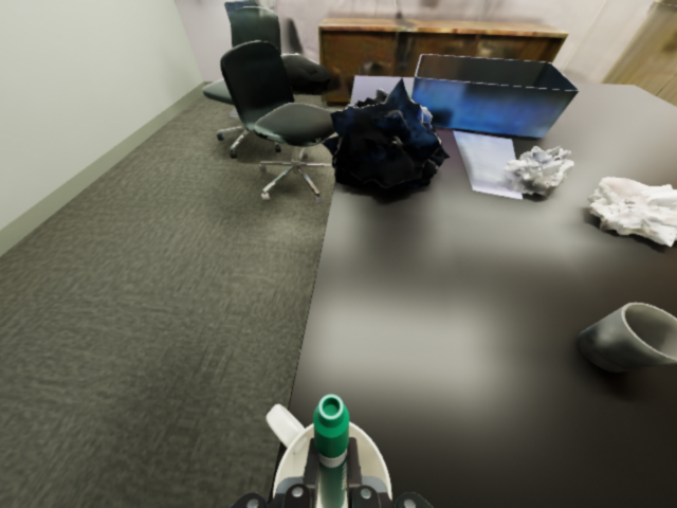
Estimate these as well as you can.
The distance between the camera and the blue open-topped box at [476, 97] comes out to 27.7 in.
The 3D distance between the point at [272, 336] and the blue open-topped box at [476, 97] comes to 45.5 in.
Of the point at [285, 74] and the small cup at [620, 340], nearest the camera position is the small cup at [620, 340].
From the lens, the point at [445, 235] is about 19.3 in away.
Between the point at [215, 239] and the point at [21, 502], the one closer to the camera is the point at [21, 502].
Comparing how far the point at [586, 368] and the point at [272, 336] are from the camera, the farther is the point at [272, 336].
